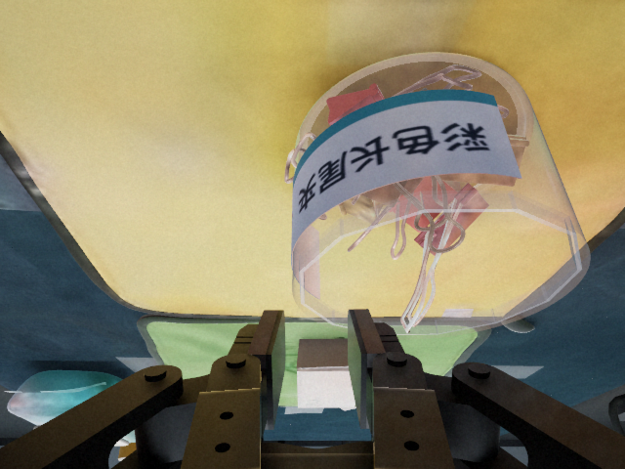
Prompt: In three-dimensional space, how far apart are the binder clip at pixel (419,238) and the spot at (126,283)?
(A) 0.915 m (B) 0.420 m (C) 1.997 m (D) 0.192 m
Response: (D)

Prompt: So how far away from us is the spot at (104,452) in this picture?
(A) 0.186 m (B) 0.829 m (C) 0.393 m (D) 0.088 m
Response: (D)

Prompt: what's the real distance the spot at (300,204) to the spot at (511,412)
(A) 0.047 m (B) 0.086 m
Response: (B)

